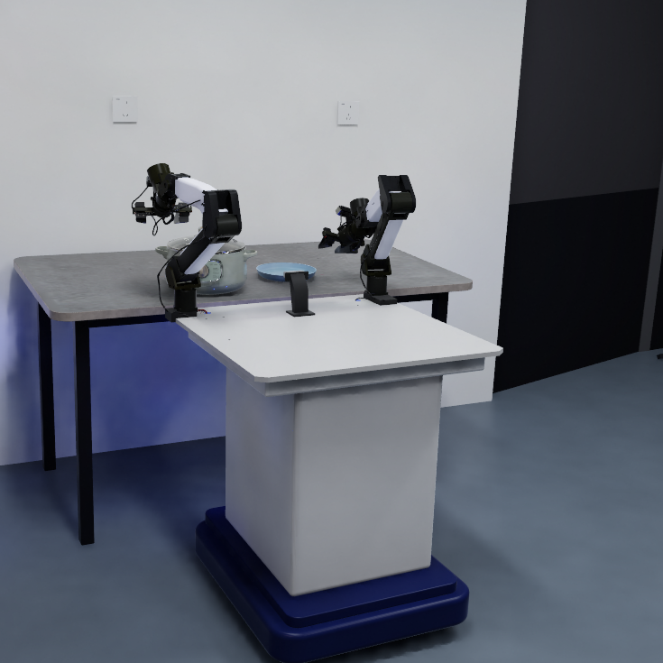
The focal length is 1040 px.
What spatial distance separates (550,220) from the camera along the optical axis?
4.67 m

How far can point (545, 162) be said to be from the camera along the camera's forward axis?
4.55m

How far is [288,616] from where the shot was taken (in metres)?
2.54

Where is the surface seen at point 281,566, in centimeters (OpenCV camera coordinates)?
(-12.6, 59.7, 265.6)

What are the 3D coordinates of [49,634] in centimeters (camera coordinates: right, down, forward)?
(-73.1, 78.5, 270.5)

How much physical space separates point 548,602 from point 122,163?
2.01 metres

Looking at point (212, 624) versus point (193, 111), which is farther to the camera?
point (193, 111)

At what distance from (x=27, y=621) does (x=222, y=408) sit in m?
1.41

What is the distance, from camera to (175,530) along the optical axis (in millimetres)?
3288

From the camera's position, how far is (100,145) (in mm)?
3567

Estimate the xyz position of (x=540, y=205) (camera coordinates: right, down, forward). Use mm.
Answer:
(923, -557, 4595)

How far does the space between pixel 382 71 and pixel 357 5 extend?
26.1 cm

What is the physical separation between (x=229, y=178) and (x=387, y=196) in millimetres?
1068

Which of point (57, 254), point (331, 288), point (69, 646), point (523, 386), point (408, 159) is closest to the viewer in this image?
point (69, 646)

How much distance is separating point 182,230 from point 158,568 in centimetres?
128.0

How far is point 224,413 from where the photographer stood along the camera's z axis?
13.263ft

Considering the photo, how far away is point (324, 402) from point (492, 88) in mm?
2119

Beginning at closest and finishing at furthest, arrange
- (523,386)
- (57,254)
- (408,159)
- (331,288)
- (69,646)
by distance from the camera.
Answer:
(69,646) < (331,288) < (57,254) < (408,159) < (523,386)

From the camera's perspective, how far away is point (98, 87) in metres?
3.51

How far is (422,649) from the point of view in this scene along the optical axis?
270.8cm

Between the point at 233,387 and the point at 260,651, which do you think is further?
the point at 233,387

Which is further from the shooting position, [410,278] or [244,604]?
[410,278]

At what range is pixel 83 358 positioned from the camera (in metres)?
3.01
